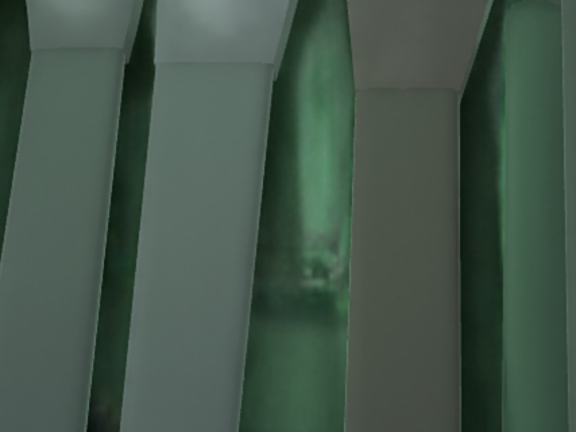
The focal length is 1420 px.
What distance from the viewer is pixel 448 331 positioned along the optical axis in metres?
0.250

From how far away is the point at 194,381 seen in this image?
0.249 m

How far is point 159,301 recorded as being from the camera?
25.7cm

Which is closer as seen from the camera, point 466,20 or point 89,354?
point 89,354

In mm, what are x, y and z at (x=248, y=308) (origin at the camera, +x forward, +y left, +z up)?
(257, 7, -17)

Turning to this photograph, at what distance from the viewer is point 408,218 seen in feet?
0.859

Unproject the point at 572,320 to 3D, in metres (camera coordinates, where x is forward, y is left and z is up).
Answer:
(0.236, -0.048, -0.018)

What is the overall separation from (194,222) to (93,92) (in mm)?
36

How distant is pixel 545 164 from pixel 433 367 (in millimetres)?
49

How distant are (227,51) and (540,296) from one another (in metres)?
0.079

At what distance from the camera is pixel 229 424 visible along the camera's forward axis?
245 mm

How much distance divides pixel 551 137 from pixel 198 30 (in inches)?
2.84

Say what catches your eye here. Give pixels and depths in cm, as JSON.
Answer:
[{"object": "ring spanner", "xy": [413, 277], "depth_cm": 25.6}]

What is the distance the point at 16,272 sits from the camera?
263mm

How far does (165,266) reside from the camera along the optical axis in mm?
260

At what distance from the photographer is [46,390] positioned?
250 millimetres
